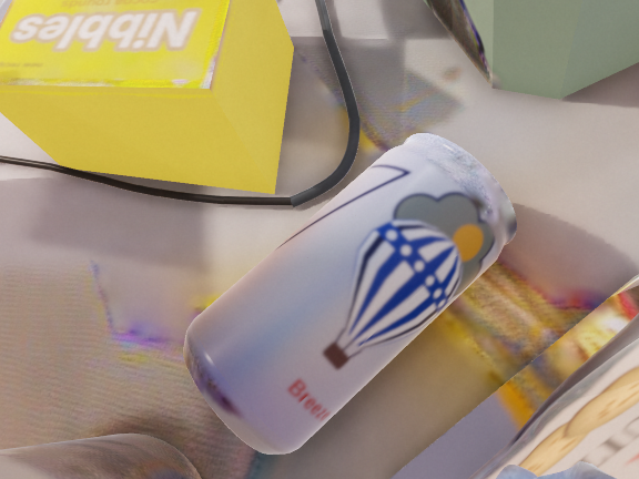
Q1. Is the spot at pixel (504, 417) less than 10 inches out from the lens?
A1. Yes.

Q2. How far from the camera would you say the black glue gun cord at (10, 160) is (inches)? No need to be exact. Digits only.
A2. 9

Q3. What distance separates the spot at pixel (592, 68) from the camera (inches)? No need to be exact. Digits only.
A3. 8

